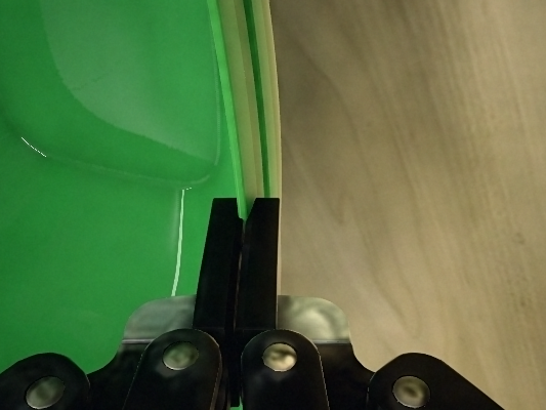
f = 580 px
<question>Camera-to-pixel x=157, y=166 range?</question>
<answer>23.0 cm</answer>
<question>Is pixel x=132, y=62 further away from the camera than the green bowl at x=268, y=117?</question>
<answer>yes</answer>
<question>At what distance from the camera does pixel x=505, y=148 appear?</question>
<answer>19.4 cm</answer>
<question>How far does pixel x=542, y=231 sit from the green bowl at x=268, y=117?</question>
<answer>13.1 cm</answer>
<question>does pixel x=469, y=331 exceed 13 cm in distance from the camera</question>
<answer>yes</answer>
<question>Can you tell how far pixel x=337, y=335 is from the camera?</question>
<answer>9.5 cm</answer>
